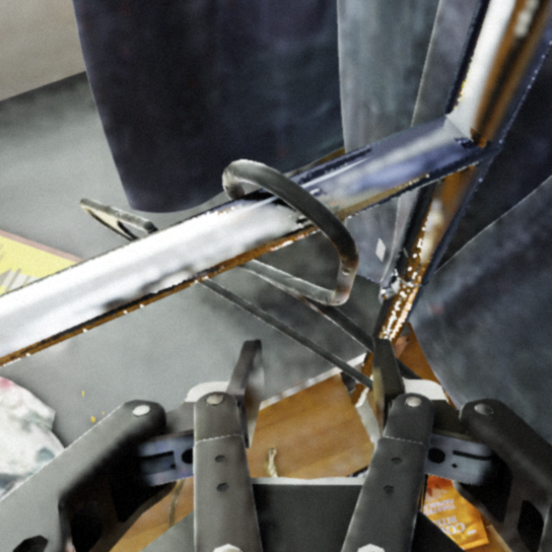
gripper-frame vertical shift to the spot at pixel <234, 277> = Down by 108 mm.
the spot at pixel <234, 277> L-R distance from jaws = Left by 120 mm.
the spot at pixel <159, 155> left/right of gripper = Left.
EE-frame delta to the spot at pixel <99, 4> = Left by 144 mm / up by 149 mm / forward by 198 mm.
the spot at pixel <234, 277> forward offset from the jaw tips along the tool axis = 408 mm.
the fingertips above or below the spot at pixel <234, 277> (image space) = Below.
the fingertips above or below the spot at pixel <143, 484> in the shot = Above.
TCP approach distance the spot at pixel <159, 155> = 299 mm.
